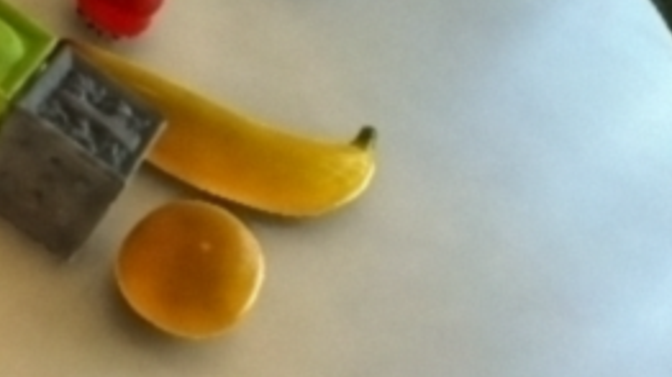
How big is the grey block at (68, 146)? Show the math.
True size ≈ 7.5 cm
Endpoints: (14, 225), (115, 79)
Size in the image = sqrt((115 - 14)^2 + (225 - 79)^2) = 178 px
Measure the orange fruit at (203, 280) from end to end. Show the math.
True size ≈ 5.8 cm
Endpoints: (141, 218), (240, 317)
Size in the image = sqrt((240 - 141)^2 + (317 - 218)^2) = 140 px
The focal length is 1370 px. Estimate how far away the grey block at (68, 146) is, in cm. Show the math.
Distance from the camera = focal length * true size / size in the image = 1370 * 7.5 / 178 = 57.7 cm
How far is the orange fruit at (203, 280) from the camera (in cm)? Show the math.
Distance from the camera = focal length * true size / size in the image = 1370 * 5.8 / 140 = 56.8 cm
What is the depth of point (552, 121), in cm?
89.3
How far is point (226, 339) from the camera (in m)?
0.610
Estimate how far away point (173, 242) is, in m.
0.551
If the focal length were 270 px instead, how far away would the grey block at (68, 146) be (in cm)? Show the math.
Distance from the camera = focal length * true size / size in the image = 270 * 7.5 / 178 = 11.4 cm
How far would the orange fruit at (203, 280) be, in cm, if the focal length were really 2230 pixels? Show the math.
Distance from the camera = focal length * true size / size in the image = 2230 * 5.8 / 140 = 92.4 cm
